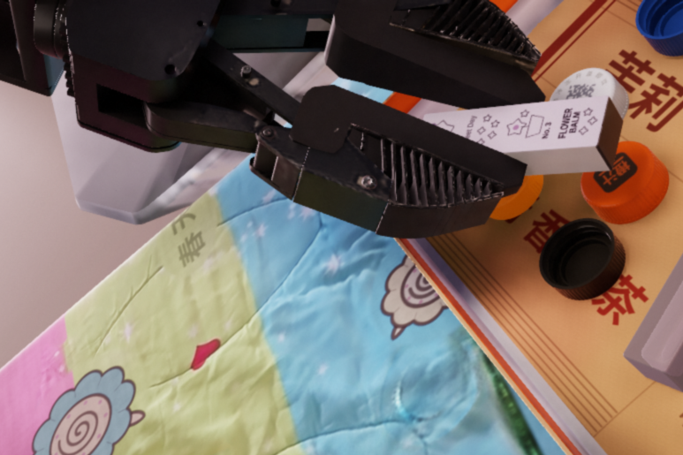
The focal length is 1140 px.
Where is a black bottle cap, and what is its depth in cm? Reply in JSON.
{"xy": [575, 252], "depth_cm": 44.6}
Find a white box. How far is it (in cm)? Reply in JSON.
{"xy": [549, 138], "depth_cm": 40.7}
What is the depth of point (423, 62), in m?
0.423
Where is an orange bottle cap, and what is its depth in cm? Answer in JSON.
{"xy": [640, 183], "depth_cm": 42.6}
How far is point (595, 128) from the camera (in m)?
0.397
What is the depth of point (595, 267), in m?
0.436
